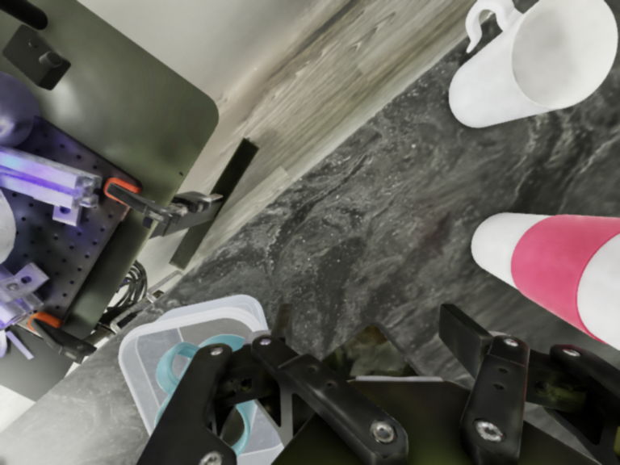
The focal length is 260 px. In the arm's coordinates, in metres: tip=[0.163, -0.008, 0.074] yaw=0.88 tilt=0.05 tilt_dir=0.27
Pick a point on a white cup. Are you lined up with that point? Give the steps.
White cup: at (538, 62)
Where the gripper would land: (338, 254)
Gap right in the picture ~ 0.165 m
Gap up in the picture ~ 0.180 m
Picture right, in the arm's axes = (cos(yaw), sin(yaw)) = (cos(0.88), sin(0.88)) = (0.637, 0.771)
Picture up, in the arm's axes = (-sin(yaw), cos(yaw)) = (-0.771, 0.637)
Move = gap right * picture right + gap up * picture up = 0.165 * (0.637, 0.771) + 0.180 * (-0.771, 0.637) = (-0.034, 0.242) m
New position = tip + move = (0.163, -0.008) + (-0.034, 0.242) = (0.129, 0.234) m
Length of the move = sqrt((-0.034)**2 + 0.242**2) = 0.244 m
Lined up (within 0.02 m)? 0.244 >= 0.02, so no
